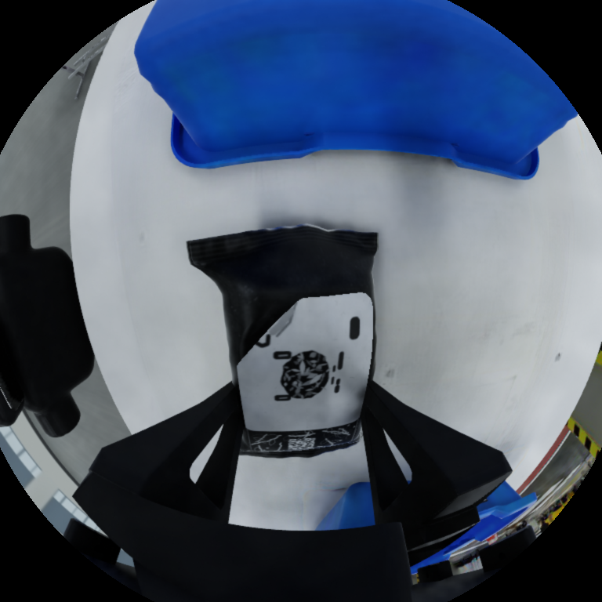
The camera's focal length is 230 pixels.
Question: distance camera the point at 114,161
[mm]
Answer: 112 millimetres

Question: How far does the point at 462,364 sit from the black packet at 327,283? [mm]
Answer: 122 millimetres

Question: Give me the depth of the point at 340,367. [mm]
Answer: 86 millimetres

